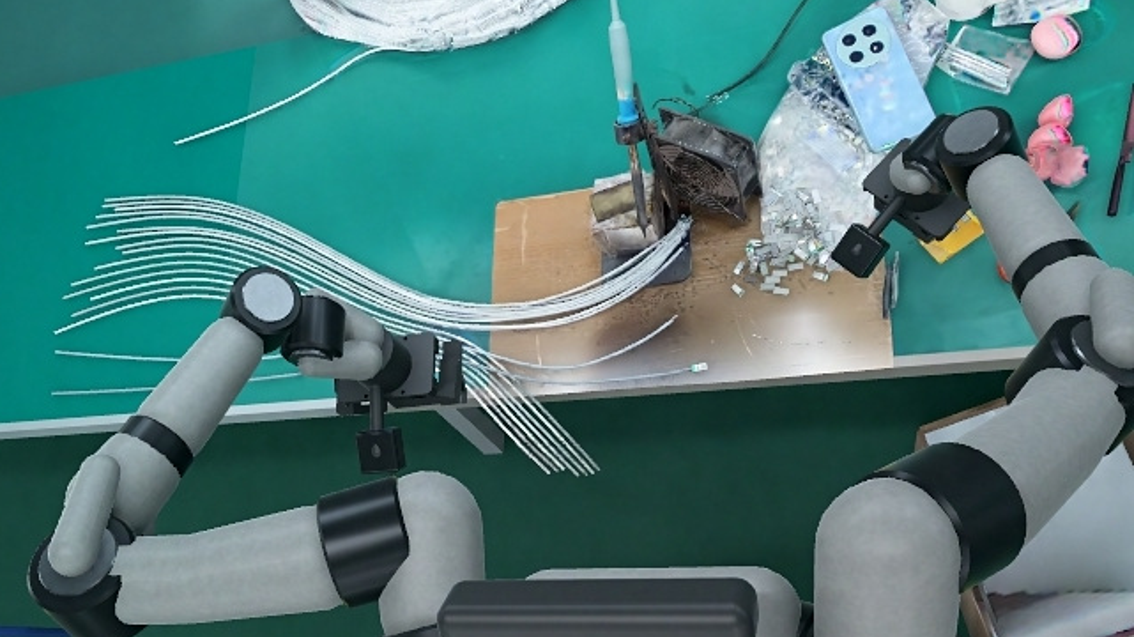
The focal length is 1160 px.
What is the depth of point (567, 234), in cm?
144.5
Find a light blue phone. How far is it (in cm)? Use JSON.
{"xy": [873, 96], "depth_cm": 131.8}
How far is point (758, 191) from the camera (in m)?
1.356
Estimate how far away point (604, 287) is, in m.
1.396
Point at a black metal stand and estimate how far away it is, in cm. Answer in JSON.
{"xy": [625, 137], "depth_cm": 121.5}
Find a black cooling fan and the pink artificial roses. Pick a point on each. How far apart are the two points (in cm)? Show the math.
Black cooling fan: at (717, 181), depth ≈ 131.0 cm
Pink artificial roses: at (1058, 158), depth ≈ 122.2 cm
Difference in the image plane ≈ 34.1 cm
Depth difference = 131.0 - 122.2 = 8.8 cm
Total distance = √(difference in the image plane² + depth difference²) = √(34.1² + 8.8²) = 35.2 cm
